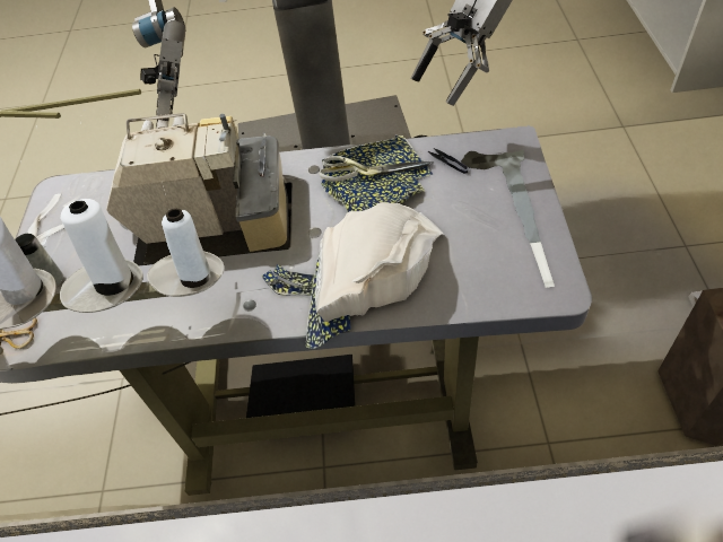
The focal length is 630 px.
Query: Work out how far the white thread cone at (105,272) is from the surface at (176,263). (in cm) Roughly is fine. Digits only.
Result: 11
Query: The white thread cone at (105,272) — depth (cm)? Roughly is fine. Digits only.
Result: 98
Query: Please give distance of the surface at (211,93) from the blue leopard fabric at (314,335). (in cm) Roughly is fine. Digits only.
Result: 204
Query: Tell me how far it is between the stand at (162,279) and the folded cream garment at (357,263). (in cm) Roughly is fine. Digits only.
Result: 32
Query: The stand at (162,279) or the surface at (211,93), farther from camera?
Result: surface at (211,93)
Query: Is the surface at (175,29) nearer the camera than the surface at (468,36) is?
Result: no
